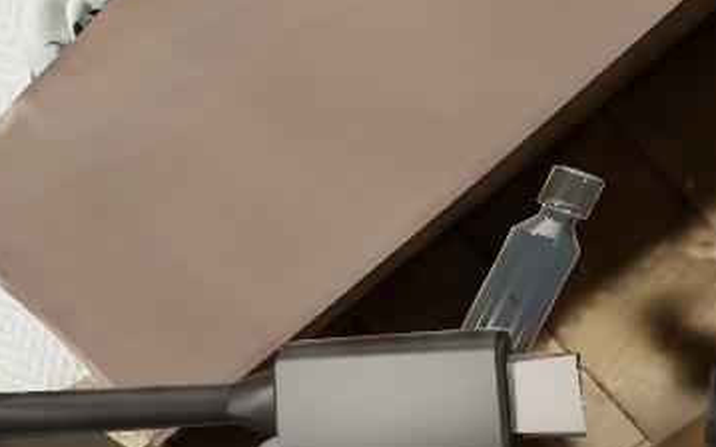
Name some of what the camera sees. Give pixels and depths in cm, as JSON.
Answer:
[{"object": "small clear bottle", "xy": [537, 248], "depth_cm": 29.7}]

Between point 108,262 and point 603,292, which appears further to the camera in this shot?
point 603,292

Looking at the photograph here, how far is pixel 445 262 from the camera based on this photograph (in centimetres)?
33.5

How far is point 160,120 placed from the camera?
15.7 centimetres

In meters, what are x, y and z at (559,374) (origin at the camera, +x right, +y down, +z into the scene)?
(0.020, 0.015, 0.063)

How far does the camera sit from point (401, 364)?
67 millimetres

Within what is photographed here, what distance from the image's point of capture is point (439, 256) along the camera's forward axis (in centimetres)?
33.6

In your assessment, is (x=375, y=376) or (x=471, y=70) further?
(x=471, y=70)

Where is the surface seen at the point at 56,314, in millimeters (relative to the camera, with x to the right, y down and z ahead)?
(-80, 24, 176)

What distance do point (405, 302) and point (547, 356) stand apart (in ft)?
0.920

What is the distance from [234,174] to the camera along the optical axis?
0.157 meters

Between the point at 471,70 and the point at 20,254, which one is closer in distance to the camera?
the point at 471,70

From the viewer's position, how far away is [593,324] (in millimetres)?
319

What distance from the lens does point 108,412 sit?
0.075 meters

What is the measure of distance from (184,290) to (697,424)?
0.852 ft

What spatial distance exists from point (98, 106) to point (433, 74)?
0.264ft

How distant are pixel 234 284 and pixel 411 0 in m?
0.080

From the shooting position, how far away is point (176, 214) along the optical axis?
163 mm
